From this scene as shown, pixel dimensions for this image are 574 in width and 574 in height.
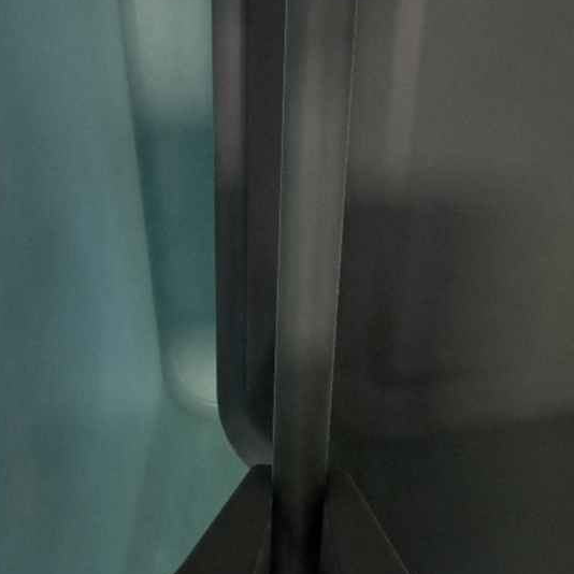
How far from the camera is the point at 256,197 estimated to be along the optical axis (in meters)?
0.163

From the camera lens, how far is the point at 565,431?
0.595 feet

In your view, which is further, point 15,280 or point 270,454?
point 270,454

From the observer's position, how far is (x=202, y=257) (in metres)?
0.227

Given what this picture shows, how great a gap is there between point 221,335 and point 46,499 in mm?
54

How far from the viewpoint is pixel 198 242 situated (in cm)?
22.4

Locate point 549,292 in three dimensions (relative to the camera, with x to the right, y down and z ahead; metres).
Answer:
(0.056, 0.001, 0.170)

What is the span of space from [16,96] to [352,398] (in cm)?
9.3

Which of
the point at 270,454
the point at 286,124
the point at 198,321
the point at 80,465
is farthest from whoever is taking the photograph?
the point at 198,321

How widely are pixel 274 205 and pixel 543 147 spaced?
2.34 inches

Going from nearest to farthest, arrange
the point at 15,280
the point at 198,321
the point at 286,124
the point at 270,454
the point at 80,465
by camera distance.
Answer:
the point at 286,124, the point at 15,280, the point at 80,465, the point at 270,454, the point at 198,321

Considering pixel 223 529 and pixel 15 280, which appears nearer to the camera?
pixel 223 529

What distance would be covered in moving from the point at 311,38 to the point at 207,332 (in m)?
0.170

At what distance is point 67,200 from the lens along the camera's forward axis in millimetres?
143

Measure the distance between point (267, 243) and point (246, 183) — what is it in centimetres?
2.5

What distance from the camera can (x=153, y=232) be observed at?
0.222 m

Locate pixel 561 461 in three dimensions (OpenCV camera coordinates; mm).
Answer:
(60, 38, 175)

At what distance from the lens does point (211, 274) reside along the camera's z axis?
22.9 centimetres

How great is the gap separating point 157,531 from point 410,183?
0.373 feet

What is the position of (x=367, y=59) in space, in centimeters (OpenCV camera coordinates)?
(1.4, -4.0, 13.8)

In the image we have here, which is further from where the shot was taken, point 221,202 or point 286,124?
point 221,202

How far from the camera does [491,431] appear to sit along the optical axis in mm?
179

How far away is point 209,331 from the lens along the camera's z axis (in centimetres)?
23.9
